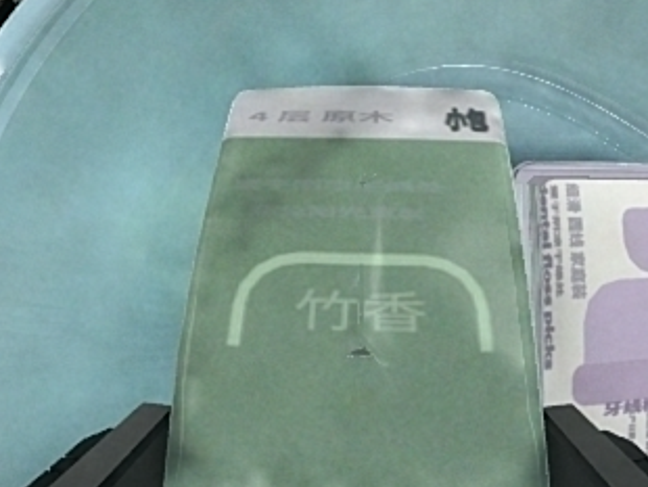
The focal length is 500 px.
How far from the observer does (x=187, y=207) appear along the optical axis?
0.131 metres

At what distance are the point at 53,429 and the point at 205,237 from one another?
64 mm

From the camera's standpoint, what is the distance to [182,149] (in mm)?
123

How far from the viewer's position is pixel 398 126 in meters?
0.085

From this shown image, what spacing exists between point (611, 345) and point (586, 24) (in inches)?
3.62

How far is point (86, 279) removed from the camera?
0.362 feet

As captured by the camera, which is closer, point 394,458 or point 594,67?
point 394,458

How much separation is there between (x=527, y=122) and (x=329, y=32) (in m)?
0.067

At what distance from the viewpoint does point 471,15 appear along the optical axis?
0.443 feet

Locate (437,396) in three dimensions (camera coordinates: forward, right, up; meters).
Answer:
(0.063, 0.014, -0.020)

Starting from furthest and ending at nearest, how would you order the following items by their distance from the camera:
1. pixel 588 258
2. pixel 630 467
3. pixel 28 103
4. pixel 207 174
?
pixel 207 174
pixel 588 258
pixel 28 103
pixel 630 467

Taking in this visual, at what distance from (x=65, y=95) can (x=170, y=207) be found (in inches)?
1.67

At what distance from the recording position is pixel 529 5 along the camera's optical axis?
5.00 inches

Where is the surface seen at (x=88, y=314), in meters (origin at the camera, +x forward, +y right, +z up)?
(0.112, -0.056, -0.018)

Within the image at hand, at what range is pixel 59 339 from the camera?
4.07 inches

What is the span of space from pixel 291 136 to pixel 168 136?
4.7 centimetres

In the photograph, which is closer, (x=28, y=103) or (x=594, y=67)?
(x=28, y=103)

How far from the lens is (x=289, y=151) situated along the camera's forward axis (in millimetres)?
84

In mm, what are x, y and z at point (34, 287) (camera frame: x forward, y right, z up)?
(97, -62, -11)

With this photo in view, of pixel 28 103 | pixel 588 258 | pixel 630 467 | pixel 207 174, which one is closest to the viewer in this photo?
pixel 630 467

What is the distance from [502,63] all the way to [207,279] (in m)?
0.123

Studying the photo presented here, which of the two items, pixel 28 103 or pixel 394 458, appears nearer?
pixel 394 458

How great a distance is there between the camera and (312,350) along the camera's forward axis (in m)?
0.067
